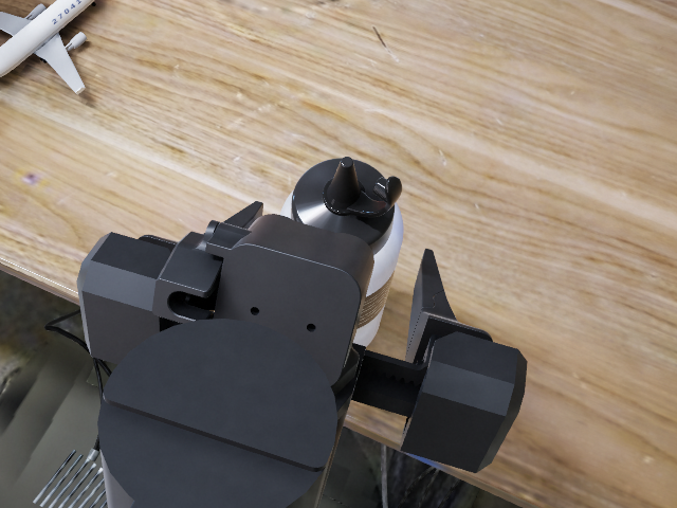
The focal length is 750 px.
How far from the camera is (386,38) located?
58.0 cm

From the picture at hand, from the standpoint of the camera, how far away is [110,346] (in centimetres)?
32.5

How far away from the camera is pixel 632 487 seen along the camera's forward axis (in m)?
0.45

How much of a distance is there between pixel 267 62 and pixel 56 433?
97.0 cm

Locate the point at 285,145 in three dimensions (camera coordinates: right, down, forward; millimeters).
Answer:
(-38, -78, 539)

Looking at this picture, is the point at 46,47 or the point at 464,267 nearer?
the point at 464,267

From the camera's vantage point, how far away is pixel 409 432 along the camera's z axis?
0.31 meters

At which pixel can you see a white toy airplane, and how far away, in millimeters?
(48, 28), 548 millimeters

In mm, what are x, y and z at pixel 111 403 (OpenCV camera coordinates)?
(-54, 36, 178)

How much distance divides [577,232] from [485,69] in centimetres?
14.6

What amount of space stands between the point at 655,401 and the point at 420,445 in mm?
230

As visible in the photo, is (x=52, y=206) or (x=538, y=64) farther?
(x=538, y=64)

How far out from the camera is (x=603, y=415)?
1.541ft

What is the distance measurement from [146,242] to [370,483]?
1057mm

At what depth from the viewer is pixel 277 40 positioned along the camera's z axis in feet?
1.89

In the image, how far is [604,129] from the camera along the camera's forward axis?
554mm

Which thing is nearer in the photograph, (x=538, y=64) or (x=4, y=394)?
(x=538, y=64)

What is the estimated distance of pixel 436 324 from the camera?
0.31 meters
